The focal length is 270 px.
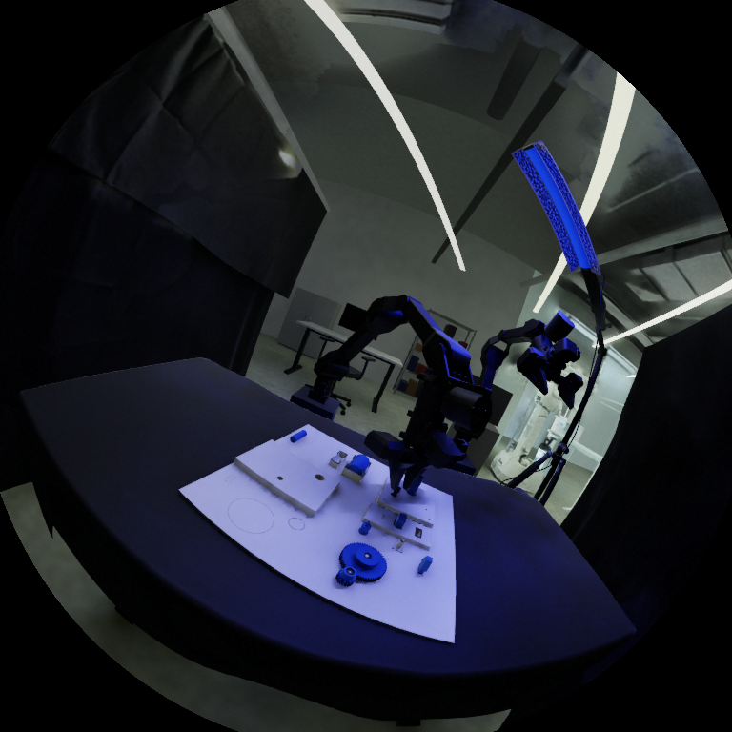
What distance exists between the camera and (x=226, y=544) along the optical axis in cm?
22.6

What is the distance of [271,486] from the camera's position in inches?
13.63

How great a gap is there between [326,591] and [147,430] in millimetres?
358

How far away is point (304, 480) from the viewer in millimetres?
388

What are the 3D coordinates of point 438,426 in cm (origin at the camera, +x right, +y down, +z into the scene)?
(12.2, 10.1, 42.6)

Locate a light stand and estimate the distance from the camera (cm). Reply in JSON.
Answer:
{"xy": [582, 254], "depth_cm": 50.2}

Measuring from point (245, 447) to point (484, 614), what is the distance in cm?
47.2

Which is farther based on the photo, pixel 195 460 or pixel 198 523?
pixel 195 460

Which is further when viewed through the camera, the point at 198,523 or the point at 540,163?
the point at 540,163

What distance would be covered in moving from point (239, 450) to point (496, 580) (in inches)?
19.31

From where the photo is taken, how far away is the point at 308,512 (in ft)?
1.091

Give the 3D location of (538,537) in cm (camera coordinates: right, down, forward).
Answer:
(41.3, 41.1, 45.4)

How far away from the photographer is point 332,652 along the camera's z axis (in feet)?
0.475

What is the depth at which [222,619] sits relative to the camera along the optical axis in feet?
0.454

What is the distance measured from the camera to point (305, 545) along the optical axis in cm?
27.5

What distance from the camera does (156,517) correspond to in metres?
0.203

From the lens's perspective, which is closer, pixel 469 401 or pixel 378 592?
pixel 378 592

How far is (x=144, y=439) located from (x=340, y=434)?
1.514ft
